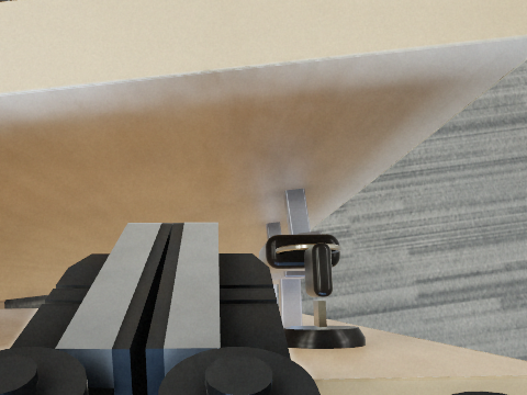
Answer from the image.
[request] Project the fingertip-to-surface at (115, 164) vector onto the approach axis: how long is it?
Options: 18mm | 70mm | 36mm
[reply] 70mm
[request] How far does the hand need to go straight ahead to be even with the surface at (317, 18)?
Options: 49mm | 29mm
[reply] 29mm
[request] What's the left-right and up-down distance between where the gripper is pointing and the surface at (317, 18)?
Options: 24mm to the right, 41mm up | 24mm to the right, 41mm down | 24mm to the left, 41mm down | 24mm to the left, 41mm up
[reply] 24mm to the right, 41mm up
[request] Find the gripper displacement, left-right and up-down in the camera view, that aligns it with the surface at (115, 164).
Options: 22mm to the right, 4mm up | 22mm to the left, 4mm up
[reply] 22mm to the left, 4mm up
